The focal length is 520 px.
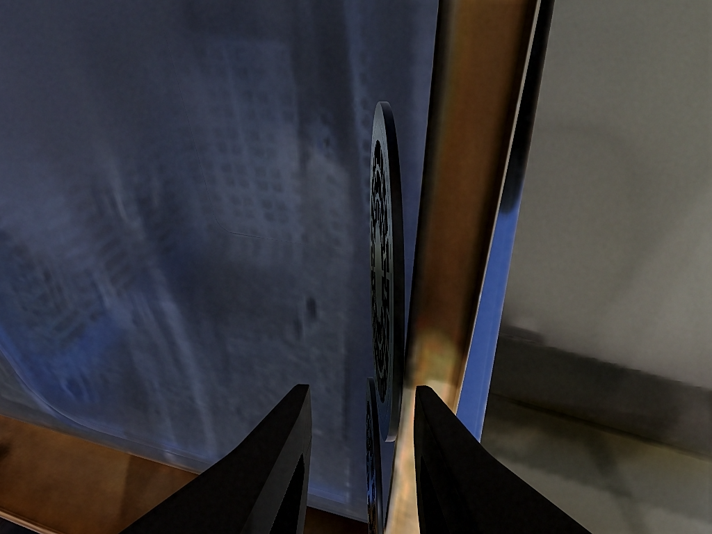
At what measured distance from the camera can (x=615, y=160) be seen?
0.415 meters

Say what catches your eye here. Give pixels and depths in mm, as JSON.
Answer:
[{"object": "black slotted disc", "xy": [382, 214], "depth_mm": 142}]

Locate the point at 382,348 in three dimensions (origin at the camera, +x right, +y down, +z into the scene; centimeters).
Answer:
(0.8, 2.4, 15.2)

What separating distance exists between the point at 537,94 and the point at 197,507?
0.153 metres

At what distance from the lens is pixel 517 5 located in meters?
0.080

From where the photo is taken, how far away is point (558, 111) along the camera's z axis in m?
0.407

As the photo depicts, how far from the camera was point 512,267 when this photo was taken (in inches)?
19.98

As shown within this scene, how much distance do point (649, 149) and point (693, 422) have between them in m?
0.325

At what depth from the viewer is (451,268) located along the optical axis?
11.5cm

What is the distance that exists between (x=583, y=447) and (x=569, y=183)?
0.361 m

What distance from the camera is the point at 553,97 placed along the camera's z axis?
402mm

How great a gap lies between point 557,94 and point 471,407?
0.264 meters

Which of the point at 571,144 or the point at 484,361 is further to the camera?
the point at 571,144

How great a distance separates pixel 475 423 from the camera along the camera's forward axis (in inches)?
10.57

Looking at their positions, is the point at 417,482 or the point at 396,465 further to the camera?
the point at 396,465

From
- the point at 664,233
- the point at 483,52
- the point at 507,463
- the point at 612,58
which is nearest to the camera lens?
the point at 483,52

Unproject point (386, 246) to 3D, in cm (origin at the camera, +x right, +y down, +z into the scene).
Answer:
(0.8, -0.5, 12.9)

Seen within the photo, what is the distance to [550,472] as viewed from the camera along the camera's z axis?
0.680m
